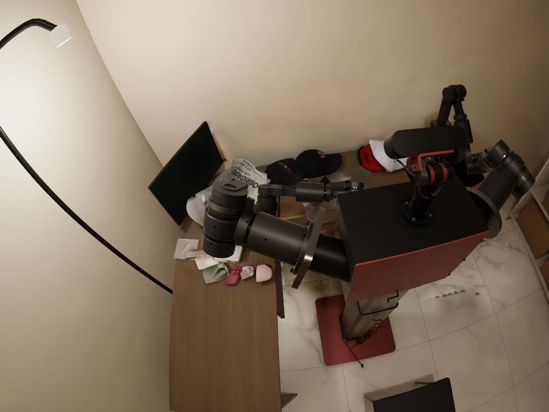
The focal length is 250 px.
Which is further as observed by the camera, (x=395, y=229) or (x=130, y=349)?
(x=130, y=349)

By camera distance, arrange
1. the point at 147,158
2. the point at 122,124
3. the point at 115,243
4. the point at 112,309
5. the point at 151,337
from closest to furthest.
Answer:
1. the point at 112,309
2. the point at 115,243
3. the point at 151,337
4. the point at 122,124
5. the point at 147,158

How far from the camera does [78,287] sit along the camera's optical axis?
603mm

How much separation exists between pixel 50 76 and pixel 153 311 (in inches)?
40.30

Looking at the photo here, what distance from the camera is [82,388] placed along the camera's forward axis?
46.3 cm

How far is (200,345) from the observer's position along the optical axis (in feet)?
2.832

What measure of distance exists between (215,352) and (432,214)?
86.4 centimetres

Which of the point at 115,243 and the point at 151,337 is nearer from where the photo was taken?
the point at 115,243

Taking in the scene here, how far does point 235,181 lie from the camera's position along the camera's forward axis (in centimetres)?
60.4

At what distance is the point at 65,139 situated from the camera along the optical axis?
24.61 inches

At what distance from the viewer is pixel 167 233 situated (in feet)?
4.180

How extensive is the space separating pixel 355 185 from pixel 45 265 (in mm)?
1012

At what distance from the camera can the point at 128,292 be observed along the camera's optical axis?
848 millimetres

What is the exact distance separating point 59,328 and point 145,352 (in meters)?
0.444

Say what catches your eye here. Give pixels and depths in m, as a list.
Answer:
- black cap [309, 160]: 1.232 m
- black monitor [200, 161]: 1.172 m

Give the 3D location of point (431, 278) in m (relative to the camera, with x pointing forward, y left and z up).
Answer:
(0.573, -0.422, -0.196)

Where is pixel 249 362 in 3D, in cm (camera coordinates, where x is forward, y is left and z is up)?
(79.9, 9.3, -56.8)

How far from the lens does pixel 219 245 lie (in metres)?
0.572
